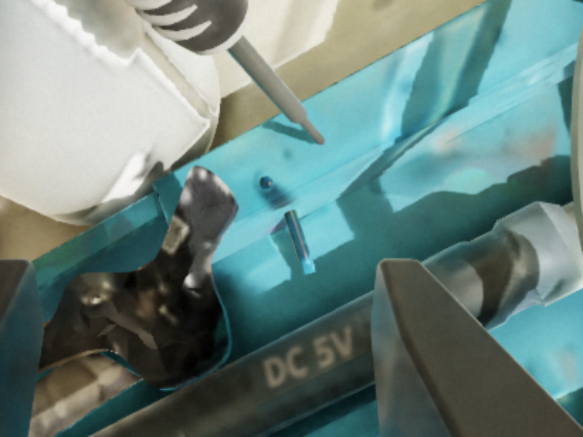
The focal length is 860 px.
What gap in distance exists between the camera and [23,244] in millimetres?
160

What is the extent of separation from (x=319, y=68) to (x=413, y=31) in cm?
1.7

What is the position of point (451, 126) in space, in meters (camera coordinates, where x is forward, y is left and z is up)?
(0.133, -0.025, 0.014)

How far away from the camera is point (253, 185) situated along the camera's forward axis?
134 millimetres

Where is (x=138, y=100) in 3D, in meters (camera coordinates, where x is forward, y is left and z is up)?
(0.125, 0.022, 0.017)

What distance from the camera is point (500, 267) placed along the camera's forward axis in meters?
0.12

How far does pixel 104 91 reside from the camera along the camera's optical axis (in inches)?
4.59

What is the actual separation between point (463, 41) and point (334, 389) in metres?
0.06

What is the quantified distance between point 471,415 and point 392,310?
1.7 centimetres

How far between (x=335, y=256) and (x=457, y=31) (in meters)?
0.04

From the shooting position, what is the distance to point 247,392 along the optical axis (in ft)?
0.41

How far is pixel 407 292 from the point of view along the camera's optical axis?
8.3 centimetres

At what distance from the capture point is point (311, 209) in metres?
0.14

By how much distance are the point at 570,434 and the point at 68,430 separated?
10.1cm

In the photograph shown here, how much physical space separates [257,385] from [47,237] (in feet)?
0.19

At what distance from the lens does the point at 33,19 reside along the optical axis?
0.10 metres

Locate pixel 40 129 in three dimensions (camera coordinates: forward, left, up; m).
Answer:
(0.113, 0.033, 0.012)

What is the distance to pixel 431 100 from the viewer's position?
12.9 cm
